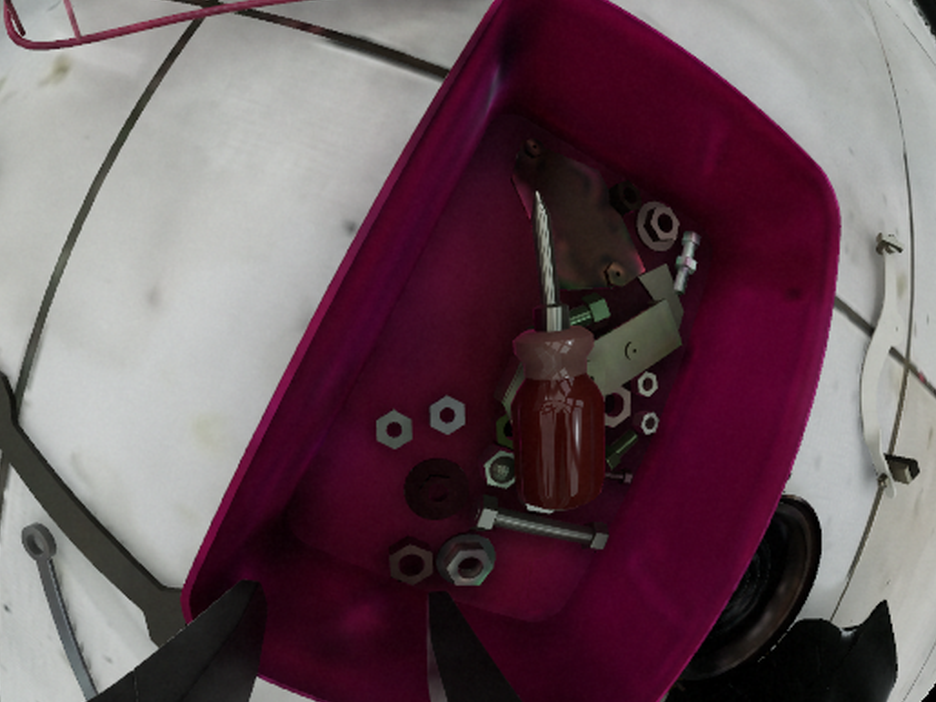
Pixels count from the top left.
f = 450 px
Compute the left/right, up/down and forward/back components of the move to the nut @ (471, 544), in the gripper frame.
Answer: 4 centimetres to the right, 4 centimetres down, 6 centimetres forward
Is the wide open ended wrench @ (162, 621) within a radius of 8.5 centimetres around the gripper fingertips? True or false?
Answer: false
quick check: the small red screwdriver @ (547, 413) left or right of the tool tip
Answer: right
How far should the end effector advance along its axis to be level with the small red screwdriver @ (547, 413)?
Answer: 5 centimetres
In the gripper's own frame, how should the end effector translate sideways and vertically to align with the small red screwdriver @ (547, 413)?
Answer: 5 centimetres to the right, 2 centimetres up
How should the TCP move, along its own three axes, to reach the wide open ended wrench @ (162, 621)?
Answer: 9 centimetres to the left, 8 centimetres down, 4 centimetres forward
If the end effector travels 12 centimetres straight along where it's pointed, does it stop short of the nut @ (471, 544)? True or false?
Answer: false
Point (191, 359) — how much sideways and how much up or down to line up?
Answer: 7 centimetres to the left, 3 centimetres up
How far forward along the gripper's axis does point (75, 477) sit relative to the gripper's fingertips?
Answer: 6 centimetres
